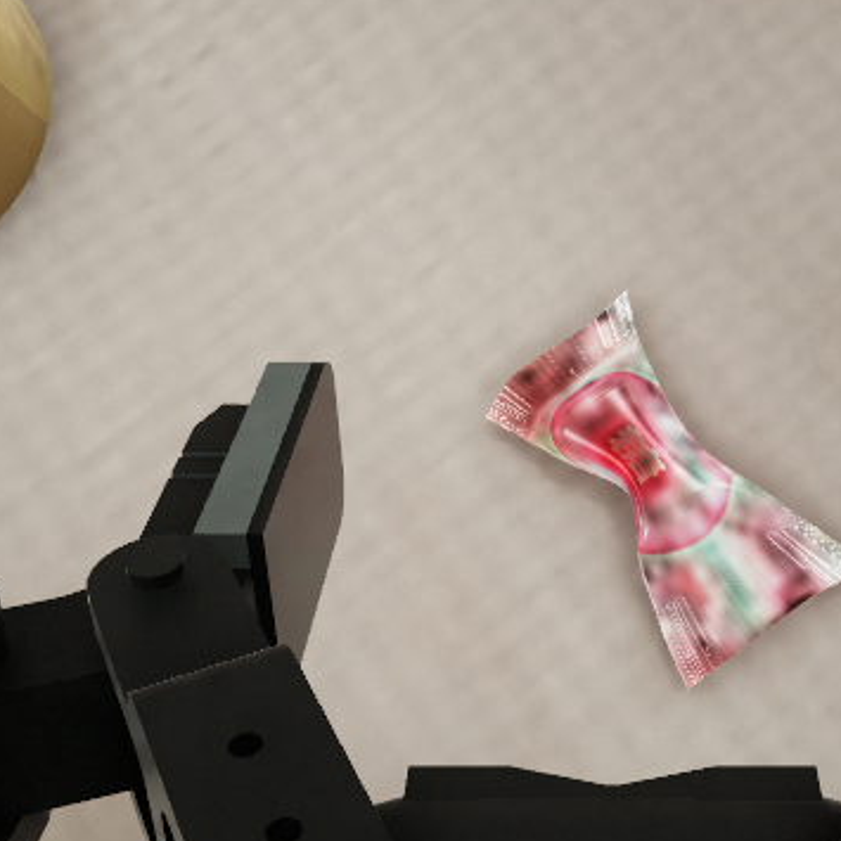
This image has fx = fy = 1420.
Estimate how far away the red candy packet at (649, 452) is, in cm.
33.5
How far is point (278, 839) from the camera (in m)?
0.095
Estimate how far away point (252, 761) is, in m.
0.098
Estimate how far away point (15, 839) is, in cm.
12.5
